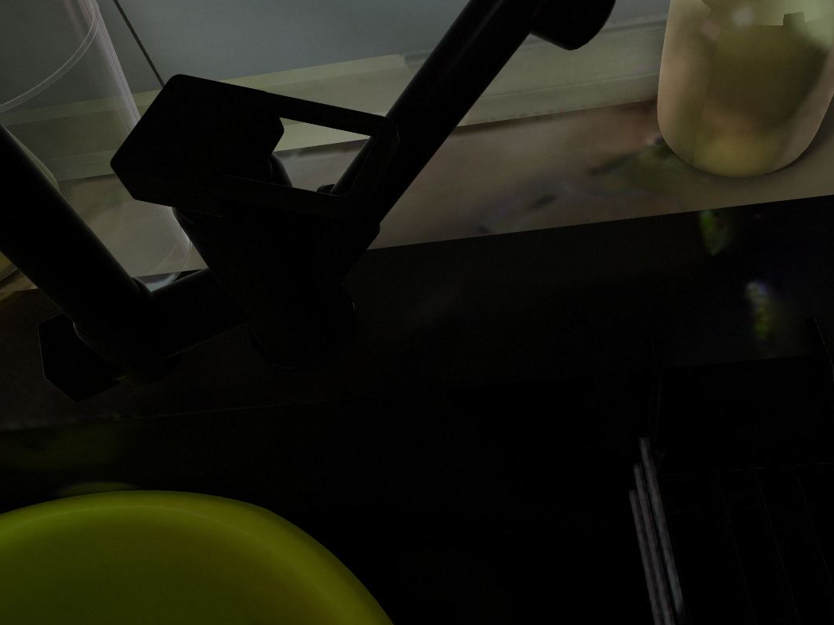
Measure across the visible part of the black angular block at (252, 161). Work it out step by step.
Real span ≈ 4.0 cm
Endpoints: (241, 213), (267, 92)
Span in pixels = √((267 - 241)² + (213 - 92)²) = 124 px
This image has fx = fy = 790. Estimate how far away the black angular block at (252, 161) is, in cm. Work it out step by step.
Distance = focal length · real span / span in pixels = 790 · 4.0 / 124 = 25.5 cm
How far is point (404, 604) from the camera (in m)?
0.440
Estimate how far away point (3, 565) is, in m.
0.400
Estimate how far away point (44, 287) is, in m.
0.258
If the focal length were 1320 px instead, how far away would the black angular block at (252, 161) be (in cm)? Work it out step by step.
Distance = focal length · real span / span in pixels = 1320 · 4.0 / 124 = 42.6 cm
